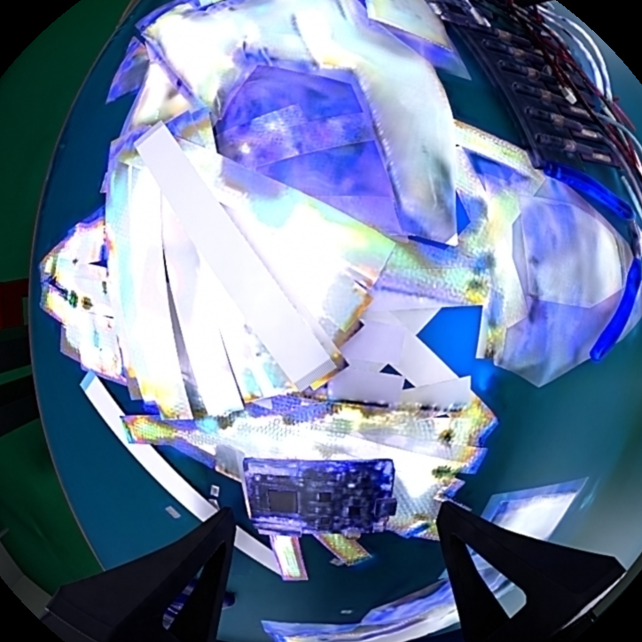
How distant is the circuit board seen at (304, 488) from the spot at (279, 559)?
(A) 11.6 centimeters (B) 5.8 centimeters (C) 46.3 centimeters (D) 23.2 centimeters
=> B
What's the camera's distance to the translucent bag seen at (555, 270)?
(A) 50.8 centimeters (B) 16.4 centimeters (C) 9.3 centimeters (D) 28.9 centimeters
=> C
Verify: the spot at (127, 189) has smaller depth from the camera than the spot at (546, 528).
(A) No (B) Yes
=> B
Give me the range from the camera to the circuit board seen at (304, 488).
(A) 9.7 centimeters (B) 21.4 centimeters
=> A
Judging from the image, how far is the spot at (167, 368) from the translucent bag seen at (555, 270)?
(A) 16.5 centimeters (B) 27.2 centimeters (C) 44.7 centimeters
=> A
